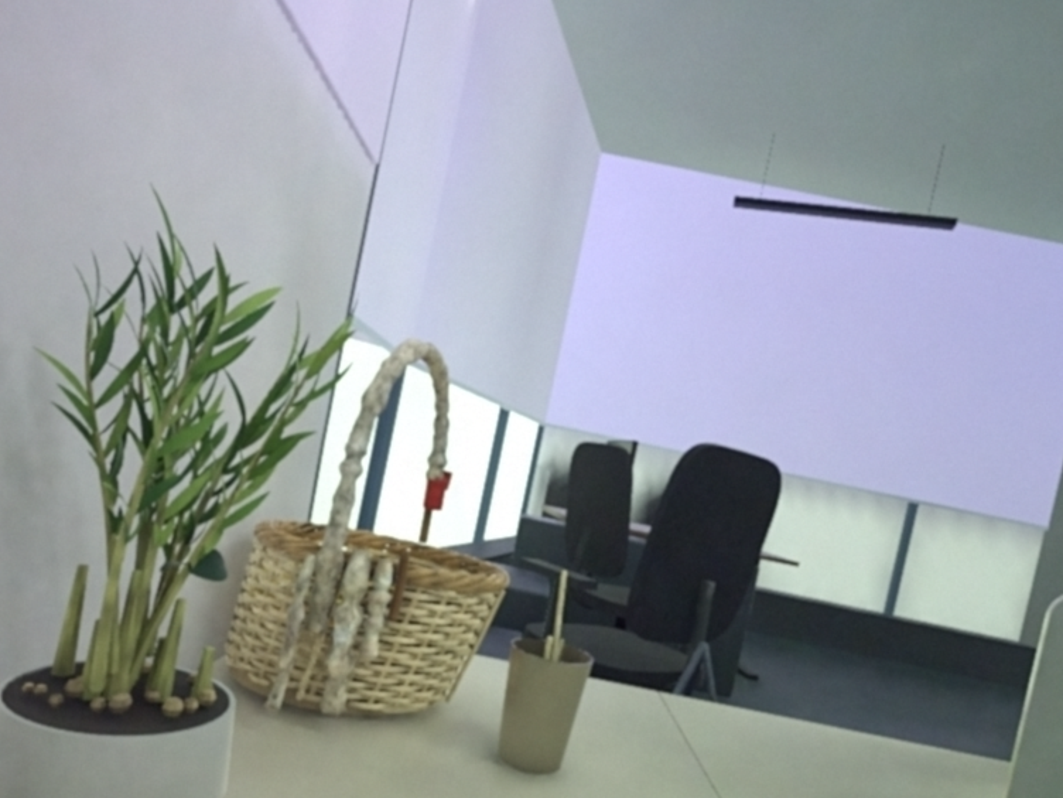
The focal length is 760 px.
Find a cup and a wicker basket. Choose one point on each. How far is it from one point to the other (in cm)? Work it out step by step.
Cup: pixel (535, 730), depth ≈ 46.3 cm
Wicker basket: pixel (400, 644), depth ≈ 49.1 cm
Gap in the image plane ≈ 9.8 cm
Depth gap = 49.1 − 46.3 = 2.8 cm
Total distance = √(gap in the image plane² + depth gap²) = √(9.8² + 2.8²) = 10.2 cm
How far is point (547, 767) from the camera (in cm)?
46.8
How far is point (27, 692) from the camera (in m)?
0.27
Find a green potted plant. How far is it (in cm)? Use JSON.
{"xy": [96, 785], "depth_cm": 25.1}
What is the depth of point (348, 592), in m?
0.45
